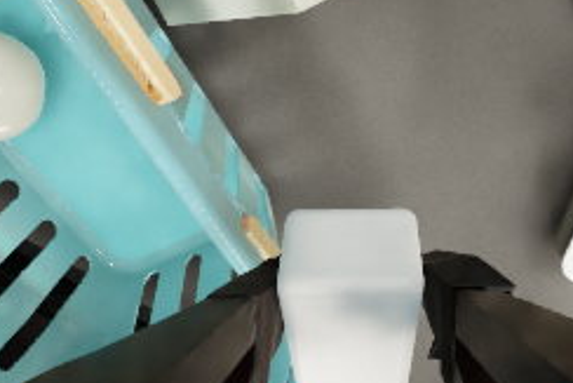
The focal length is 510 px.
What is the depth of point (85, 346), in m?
0.295
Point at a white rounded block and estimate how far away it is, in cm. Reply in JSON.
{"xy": [327, 301], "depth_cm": 10.2}
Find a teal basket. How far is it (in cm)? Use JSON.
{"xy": [111, 170], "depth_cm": 30.8}
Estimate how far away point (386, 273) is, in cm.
10.1
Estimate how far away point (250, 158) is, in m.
0.316
